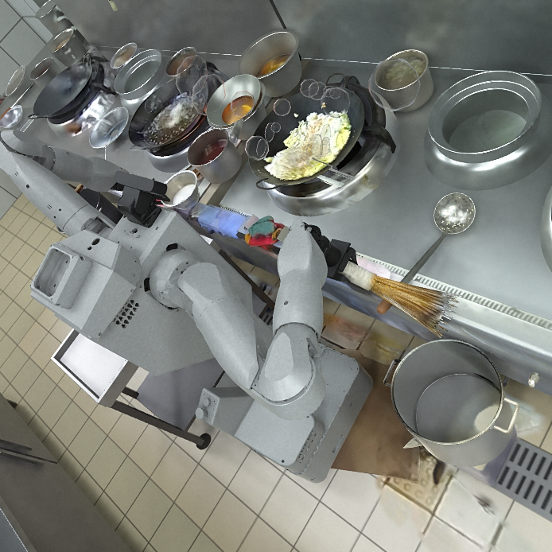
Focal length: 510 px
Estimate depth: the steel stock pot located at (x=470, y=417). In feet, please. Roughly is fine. 5 ft
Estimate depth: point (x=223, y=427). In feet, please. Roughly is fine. 6 ft
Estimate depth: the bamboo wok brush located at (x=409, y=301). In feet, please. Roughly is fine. 4 ft
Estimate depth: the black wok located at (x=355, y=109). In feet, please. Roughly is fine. 6 ft
